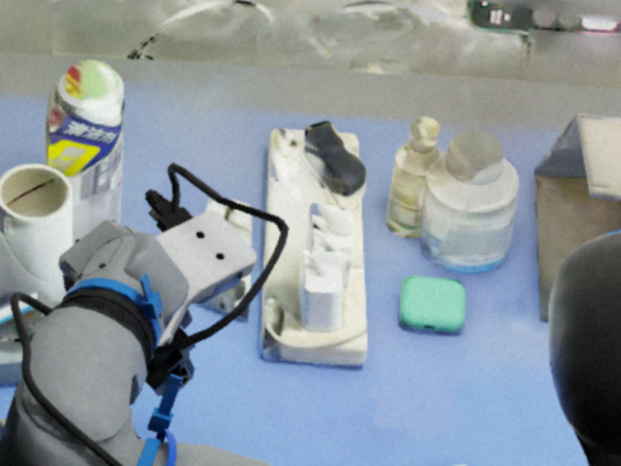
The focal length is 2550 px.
- range the small bottle at pixel (x=409, y=214) to the green earbud case at pixel (x=420, y=299): 8 cm
- the wide translucent bottle at pixel (x=455, y=214) to the point at (x=245, y=265) straight line: 34 cm
- distance from the point at (x=594, y=281) to the long cream-white block at pixel (x=304, y=166): 77 cm
